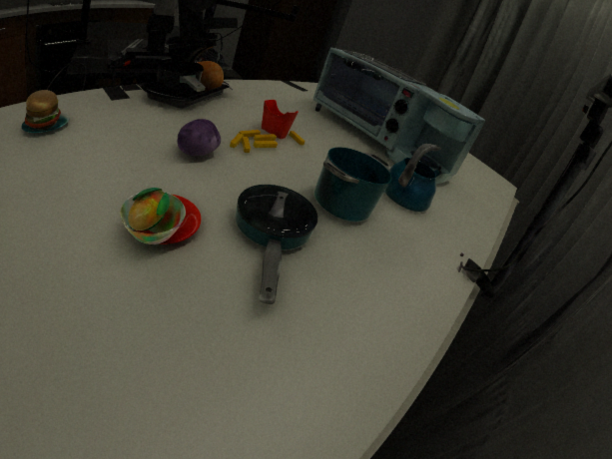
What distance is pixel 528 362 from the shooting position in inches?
16.08

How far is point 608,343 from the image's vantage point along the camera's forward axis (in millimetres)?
246

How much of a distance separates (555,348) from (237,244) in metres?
0.499

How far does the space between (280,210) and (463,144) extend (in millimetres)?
571

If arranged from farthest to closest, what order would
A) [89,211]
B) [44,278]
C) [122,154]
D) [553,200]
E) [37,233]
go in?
[122,154]
[553,200]
[89,211]
[37,233]
[44,278]

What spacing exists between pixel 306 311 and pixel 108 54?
1094mm

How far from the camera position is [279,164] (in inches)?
23.37

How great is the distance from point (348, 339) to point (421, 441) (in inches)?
18.47

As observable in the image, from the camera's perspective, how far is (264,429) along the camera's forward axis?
0.778ft

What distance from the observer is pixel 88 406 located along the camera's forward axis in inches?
7.63

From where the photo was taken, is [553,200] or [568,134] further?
[568,134]

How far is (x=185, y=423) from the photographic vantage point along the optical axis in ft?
0.717

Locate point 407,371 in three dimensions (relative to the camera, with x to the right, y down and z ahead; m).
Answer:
(0.117, 0.163, 0.328)

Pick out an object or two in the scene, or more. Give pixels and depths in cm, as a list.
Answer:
- purple plush vegetable [191, 143]: 48.0 cm
- teal pot [354, 172]: 56.9 cm
- toy hamburger [50, 98]: 42.0 cm
- teal kettle [421, 185]: 59.4 cm
- frying pan [271, 277]: 33.8 cm

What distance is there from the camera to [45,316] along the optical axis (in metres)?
0.232

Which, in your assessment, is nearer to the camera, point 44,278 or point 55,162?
point 44,278

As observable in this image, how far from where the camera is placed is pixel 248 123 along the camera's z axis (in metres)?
0.702

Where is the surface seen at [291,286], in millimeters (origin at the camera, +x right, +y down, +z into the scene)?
(-18, 68, 375)
